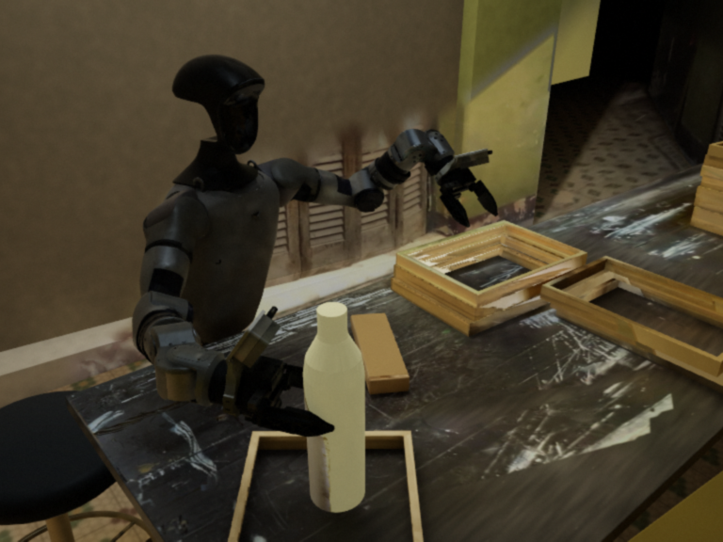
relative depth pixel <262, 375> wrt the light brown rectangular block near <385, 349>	-343 millimeters
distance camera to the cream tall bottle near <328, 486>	707 millimeters
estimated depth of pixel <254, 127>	1087 millimeters
